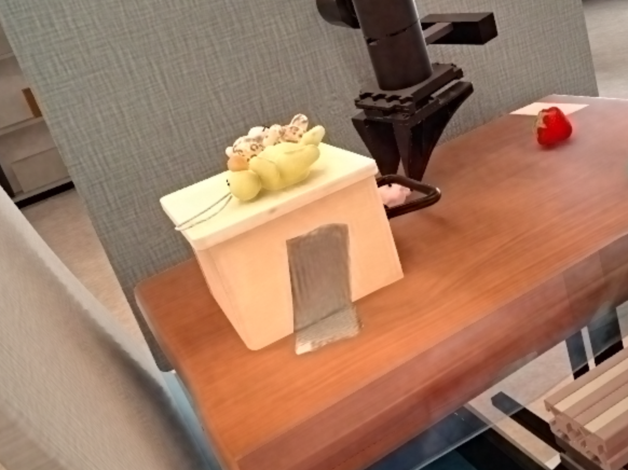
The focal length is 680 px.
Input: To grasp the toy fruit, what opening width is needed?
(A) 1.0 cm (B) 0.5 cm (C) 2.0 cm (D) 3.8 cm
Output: (D)
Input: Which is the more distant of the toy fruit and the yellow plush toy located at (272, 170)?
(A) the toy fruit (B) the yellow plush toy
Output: (A)
